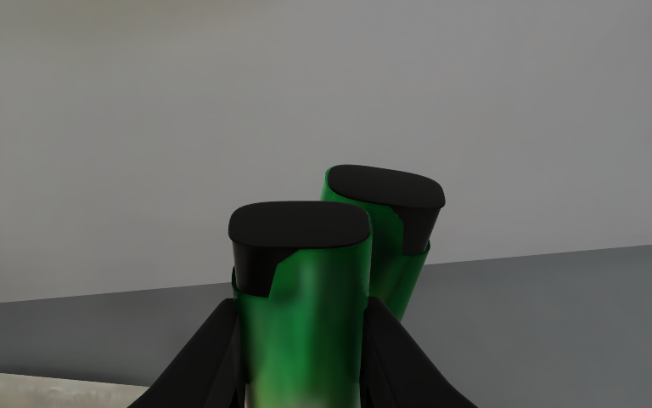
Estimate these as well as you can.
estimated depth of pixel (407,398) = 3.1 in.
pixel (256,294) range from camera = 4.1 in.
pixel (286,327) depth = 4.2 in.
